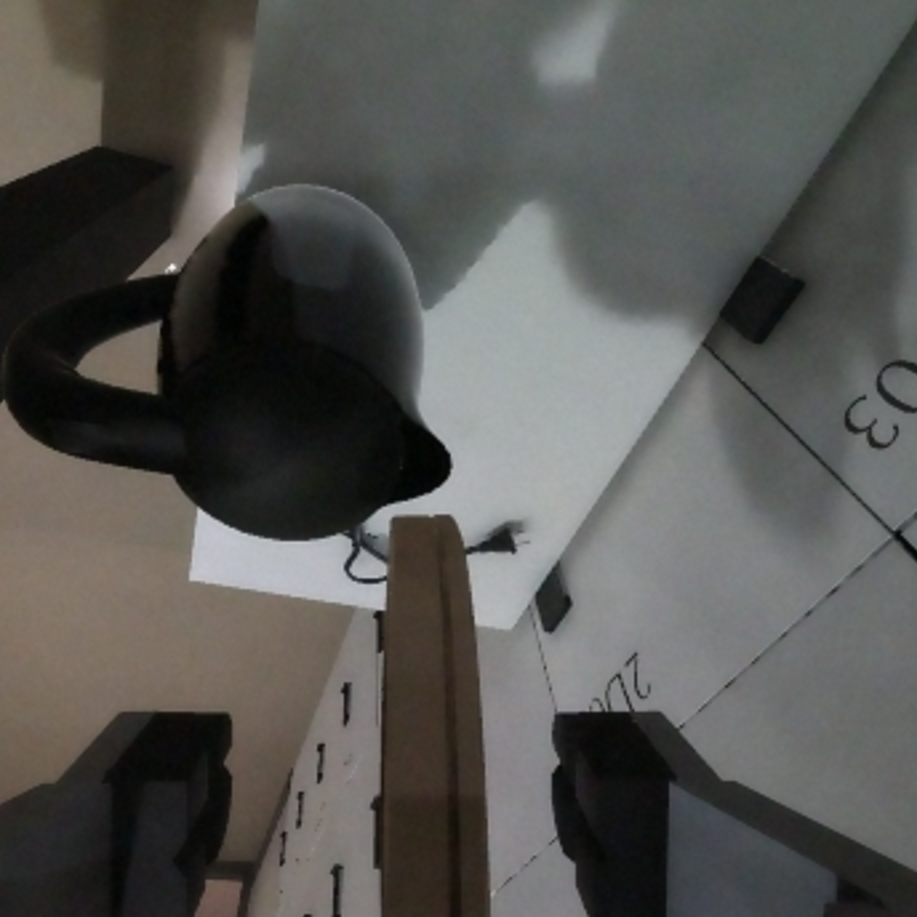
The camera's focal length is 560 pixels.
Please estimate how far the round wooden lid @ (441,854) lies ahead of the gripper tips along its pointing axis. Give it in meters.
0.014 meters
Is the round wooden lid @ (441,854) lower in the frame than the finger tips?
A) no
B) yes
B
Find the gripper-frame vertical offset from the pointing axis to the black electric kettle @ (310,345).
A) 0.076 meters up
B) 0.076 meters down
A
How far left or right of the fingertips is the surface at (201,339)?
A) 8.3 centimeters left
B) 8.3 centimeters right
A
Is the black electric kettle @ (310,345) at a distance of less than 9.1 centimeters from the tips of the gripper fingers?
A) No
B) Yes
A
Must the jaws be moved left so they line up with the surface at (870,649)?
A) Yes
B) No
B
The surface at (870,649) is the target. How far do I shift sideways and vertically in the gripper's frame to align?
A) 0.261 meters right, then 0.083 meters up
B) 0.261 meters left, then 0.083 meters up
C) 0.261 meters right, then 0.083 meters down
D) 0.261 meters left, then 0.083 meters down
C
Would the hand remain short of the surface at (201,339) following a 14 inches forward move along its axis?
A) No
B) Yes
A
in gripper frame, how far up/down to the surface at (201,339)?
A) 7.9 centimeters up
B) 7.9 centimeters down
A
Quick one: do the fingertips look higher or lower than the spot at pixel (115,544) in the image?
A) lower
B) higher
A
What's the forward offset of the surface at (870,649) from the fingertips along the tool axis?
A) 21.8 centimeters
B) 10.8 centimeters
A
